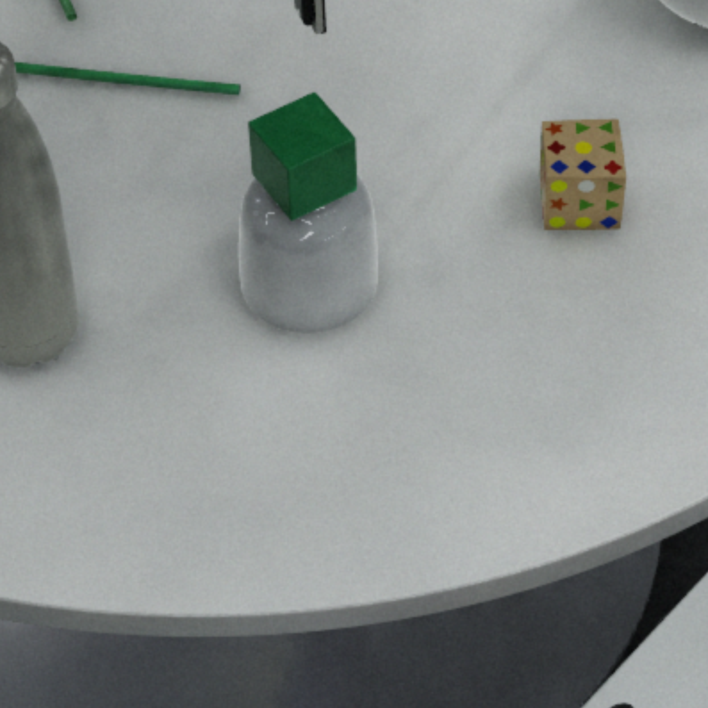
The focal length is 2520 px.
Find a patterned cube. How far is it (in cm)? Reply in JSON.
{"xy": [592, 186], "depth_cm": 168.5}
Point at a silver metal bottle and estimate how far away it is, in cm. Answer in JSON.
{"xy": [4, 286], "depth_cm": 155.4}
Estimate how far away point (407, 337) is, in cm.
165.0
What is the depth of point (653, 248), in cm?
171.0
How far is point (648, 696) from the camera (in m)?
1.484
